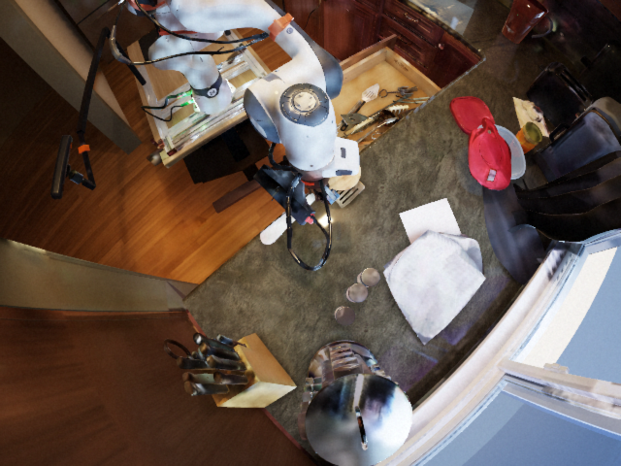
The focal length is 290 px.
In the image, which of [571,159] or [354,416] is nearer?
[354,416]

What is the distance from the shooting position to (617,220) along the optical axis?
36.0 cm

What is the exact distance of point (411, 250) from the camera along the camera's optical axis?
73.2 cm

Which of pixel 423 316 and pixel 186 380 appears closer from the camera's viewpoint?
pixel 186 380

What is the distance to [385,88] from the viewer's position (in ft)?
3.477

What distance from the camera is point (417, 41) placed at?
124.4 centimetres

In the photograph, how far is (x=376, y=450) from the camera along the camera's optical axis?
0.347 meters

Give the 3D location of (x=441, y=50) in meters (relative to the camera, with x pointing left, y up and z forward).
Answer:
(-0.644, 0.898, 1.146)

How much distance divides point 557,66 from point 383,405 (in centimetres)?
126.6

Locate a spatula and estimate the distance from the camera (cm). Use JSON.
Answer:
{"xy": [267, 234], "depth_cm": 69.3}

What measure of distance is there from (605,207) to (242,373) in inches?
32.81

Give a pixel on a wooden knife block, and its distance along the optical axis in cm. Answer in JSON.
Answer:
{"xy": [236, 385], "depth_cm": 48.9}

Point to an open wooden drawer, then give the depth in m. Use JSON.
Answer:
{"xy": [372, 66], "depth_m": 1.078}

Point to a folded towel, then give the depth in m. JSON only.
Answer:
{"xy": [436, 270], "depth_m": 0.704}

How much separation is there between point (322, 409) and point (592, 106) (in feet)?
3.271

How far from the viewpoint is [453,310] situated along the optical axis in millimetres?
674

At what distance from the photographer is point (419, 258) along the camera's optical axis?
722 millimetres

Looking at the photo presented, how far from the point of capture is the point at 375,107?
103.9cm

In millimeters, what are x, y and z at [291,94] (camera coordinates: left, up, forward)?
(26, 187, 364)

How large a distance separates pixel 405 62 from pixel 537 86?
556 mm

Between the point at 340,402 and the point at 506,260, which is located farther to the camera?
the point at 506,260
